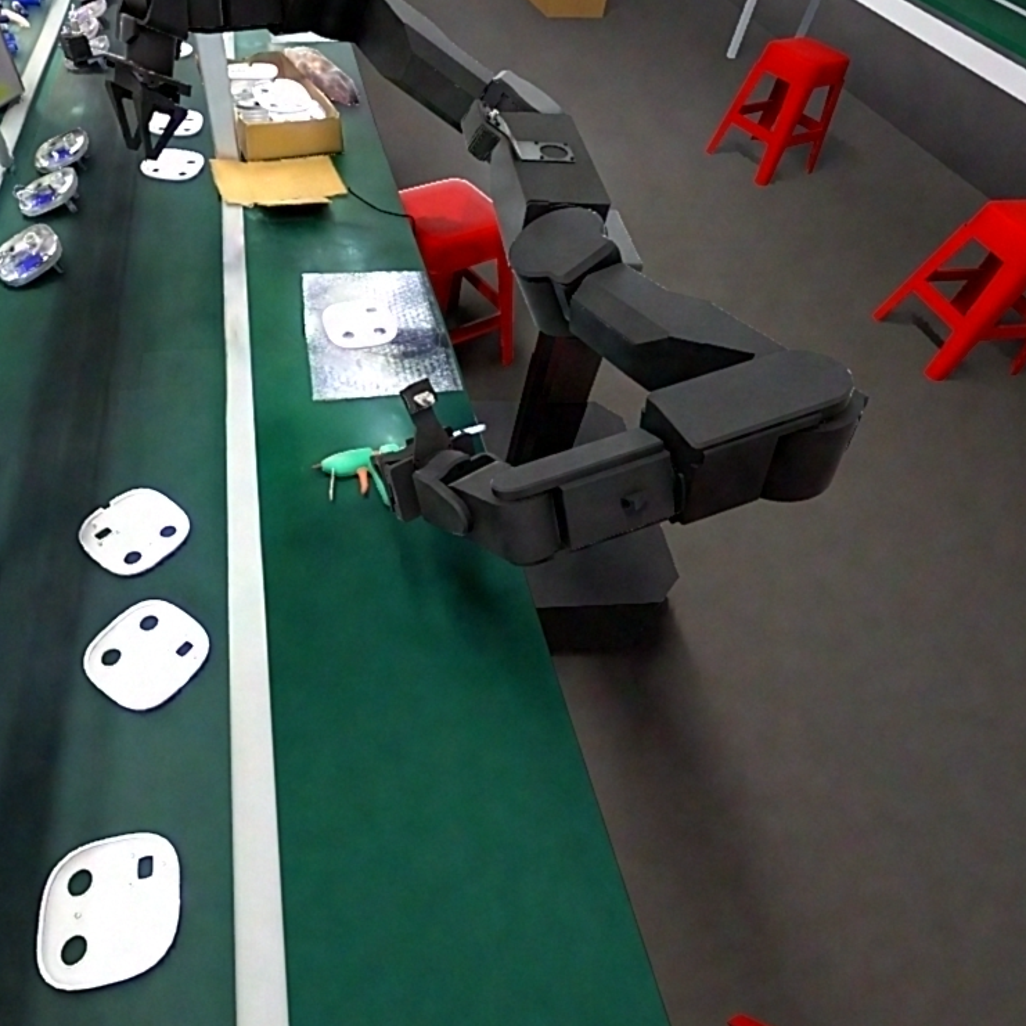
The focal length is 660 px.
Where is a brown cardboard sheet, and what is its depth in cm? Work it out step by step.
Position in the image: (277, 189)
Edge pixels: (214, 184), (341, 179)
Size in pixels = √((341 − 214)² + (184 − 179)²) = 127 px
Real size ≈ 24.4 cm
Distance = focal length × real size ÷ size in pixels = 660 × 24.4 ÷ 127 = 126.8 cm
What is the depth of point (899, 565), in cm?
180.7
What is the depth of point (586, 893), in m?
0.594
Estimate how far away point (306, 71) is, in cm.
158.2
